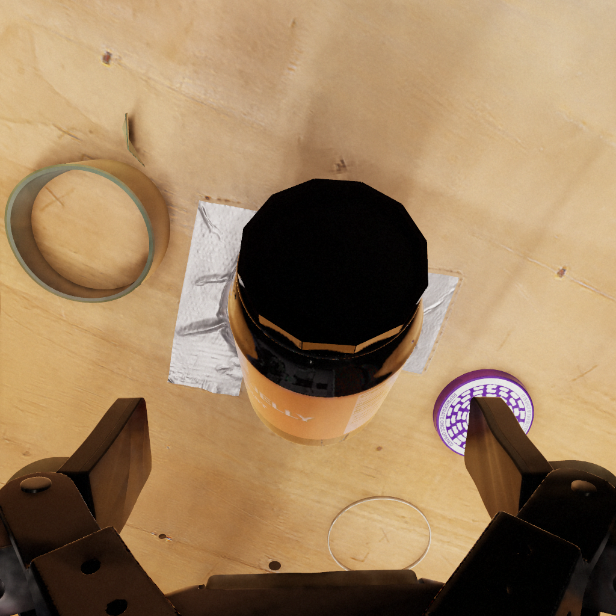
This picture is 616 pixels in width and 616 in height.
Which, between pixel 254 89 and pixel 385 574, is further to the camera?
pixel 254 89

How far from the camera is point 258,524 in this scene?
40.9 centimetres

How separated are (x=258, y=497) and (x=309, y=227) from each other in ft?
0.91

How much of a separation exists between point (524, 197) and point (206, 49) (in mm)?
199

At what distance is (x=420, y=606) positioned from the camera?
0.07 metres

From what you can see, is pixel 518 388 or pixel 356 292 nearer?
pixel 356 292

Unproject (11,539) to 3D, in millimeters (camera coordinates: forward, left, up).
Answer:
(89, 49, -38)

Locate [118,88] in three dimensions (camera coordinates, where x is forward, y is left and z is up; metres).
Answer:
(0.295, 0.103, 0.120)

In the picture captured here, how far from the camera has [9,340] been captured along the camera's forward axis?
35.0 cm

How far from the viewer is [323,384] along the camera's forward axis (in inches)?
6.97

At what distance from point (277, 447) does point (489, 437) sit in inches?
10.79

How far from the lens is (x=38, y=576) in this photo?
0.07 m

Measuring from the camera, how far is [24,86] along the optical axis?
0.29m

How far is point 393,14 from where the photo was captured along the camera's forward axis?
283 millimetres

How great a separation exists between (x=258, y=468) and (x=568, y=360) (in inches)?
8.93

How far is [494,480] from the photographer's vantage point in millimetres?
123

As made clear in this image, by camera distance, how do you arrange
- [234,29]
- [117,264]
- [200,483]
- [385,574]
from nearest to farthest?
[385,574], [234,29], [117,264], [200,483]
